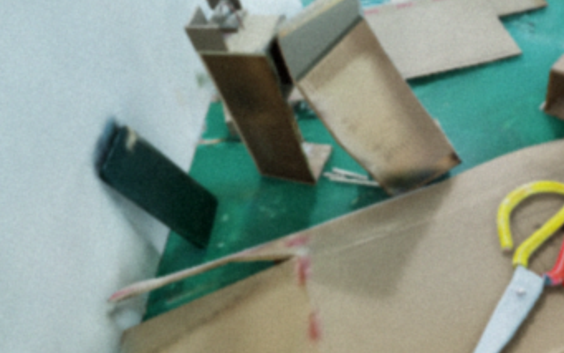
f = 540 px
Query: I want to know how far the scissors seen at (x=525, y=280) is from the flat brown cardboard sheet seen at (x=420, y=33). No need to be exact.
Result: About 48 cm, straight-line.
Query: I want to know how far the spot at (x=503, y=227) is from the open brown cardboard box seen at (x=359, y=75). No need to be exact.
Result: About 20 cm, straight-line.
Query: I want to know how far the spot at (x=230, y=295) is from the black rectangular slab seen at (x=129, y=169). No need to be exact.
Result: About 18 cm, straight-line.
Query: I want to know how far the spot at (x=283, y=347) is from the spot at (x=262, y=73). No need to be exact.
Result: About 27 cm, straight-line.
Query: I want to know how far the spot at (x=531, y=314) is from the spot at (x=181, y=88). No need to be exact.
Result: About 54 cm, straight-line.
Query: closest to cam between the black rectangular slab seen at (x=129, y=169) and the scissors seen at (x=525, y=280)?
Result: the scissors
